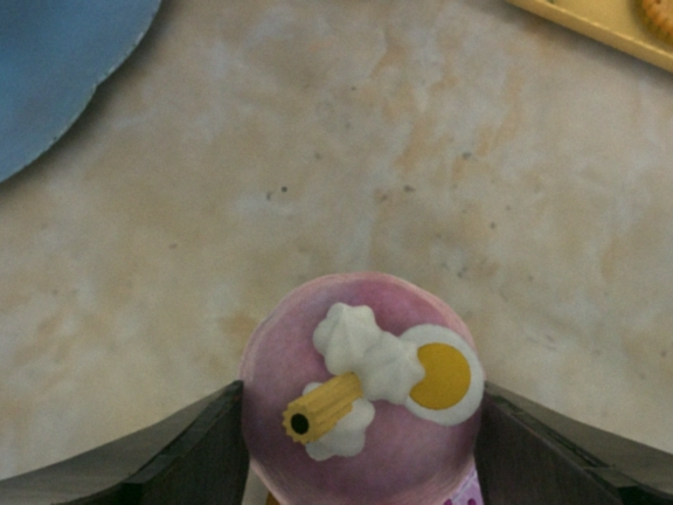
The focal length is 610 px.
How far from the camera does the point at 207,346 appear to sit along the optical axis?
9.33 inches

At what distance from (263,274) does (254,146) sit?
2.23 inches

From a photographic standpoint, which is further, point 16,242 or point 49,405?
point 16,242

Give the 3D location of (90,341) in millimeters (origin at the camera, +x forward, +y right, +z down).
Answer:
(240, -95, 34)

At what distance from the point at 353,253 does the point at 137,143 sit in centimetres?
10.5

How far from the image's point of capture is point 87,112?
0.888 feet

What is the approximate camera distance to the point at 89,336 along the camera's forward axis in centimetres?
24.1

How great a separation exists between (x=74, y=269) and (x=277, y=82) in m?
0.12

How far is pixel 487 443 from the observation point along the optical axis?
11.1 cm

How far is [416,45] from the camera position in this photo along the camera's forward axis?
27.3 centimetres

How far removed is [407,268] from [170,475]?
0.17 m

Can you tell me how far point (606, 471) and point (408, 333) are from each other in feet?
0.15

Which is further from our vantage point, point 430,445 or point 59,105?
point 59,105

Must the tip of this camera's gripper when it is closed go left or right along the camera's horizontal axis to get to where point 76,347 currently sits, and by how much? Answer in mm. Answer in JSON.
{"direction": "left", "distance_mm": 105}

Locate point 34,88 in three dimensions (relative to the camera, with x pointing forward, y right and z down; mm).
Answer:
(269, -130, -71)

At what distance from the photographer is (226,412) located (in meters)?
0.10

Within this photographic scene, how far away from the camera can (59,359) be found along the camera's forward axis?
238 mm

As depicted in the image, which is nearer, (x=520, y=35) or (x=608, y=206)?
(x=608, y=206)

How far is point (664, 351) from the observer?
227mm

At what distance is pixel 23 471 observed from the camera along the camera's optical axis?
227 millimetres

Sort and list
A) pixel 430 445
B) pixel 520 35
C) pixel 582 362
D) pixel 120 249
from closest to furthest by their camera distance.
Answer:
pixel 430 445, pixel 582 362, pixel 120 249, pixel 520 35

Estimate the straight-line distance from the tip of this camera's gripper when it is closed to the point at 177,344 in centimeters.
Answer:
13.1

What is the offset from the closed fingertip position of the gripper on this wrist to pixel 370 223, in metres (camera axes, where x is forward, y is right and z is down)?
(0.123, 0.009, -0.037)

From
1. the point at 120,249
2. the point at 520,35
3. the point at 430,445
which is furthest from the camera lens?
the point at 520,35

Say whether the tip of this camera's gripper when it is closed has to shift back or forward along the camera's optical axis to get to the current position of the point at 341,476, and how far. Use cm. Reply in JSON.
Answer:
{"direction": "back", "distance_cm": 2.3}

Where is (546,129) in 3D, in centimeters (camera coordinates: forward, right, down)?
(25.8, 9.0, -5.3)

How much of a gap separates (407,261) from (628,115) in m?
0.12
